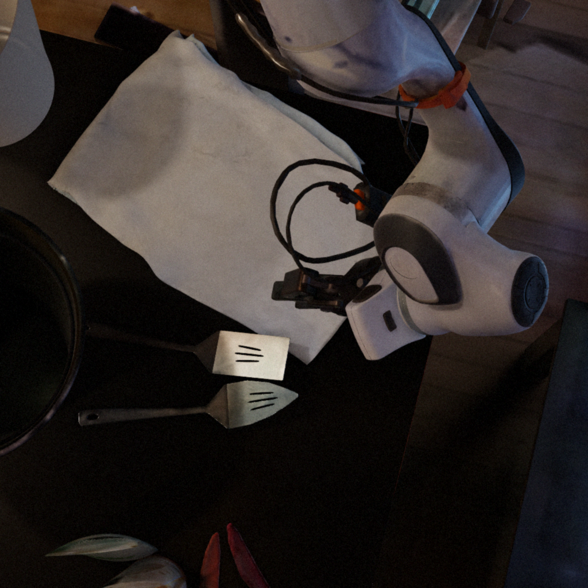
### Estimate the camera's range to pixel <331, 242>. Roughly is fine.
around 1.8 m

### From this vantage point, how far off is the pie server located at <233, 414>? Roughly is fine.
around 1.7 m

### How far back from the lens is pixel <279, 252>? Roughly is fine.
around 1.8 m

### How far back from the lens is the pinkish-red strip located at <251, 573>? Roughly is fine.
around 1.7 m

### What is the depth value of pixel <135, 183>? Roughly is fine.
around 1.8 m

